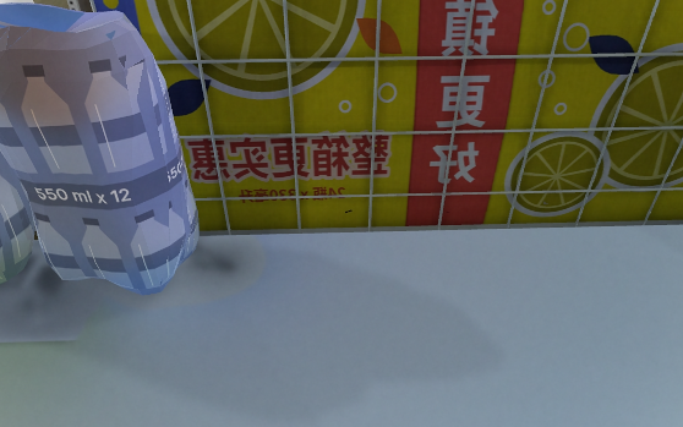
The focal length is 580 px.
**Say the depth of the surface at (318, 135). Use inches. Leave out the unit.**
21.4

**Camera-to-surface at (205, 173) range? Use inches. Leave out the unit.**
22.8

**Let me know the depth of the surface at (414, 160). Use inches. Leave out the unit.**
22.8

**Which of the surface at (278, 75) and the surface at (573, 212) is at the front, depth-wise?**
surface at (278, 75)

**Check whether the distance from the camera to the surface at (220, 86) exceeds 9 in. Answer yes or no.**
Yes.

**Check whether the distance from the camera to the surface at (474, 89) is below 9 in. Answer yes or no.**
No.

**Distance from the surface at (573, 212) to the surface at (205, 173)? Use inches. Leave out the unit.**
15.5

